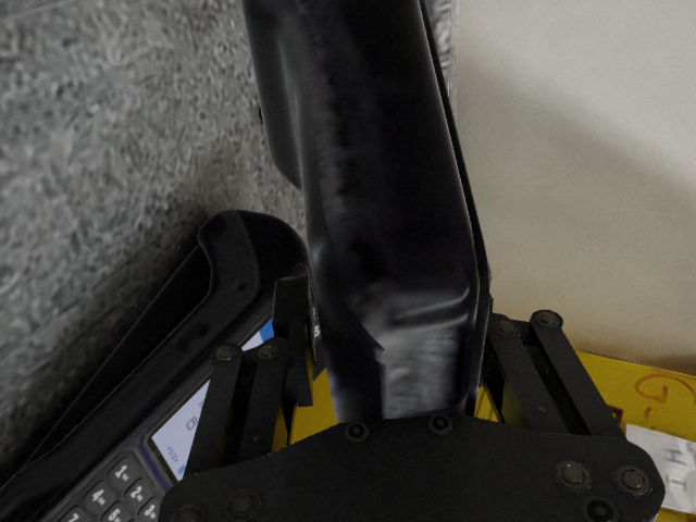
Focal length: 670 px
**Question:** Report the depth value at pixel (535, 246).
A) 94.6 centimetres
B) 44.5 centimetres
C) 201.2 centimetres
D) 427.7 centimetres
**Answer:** B) 44.5 centimetres

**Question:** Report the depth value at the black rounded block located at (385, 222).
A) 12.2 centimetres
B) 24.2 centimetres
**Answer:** A) 12.2 centimetres

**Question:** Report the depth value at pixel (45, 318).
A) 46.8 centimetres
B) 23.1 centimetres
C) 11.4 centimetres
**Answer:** B) 23.1 centimetres

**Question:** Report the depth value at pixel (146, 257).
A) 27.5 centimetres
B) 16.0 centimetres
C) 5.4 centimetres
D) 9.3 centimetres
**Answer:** A) 27.5 centimetres

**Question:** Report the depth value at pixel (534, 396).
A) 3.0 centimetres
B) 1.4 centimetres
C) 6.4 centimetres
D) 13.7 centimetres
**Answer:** D) 13.7 centimetres

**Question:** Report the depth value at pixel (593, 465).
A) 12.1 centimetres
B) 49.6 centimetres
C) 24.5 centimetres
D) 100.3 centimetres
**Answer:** A) 12.1 centimetres

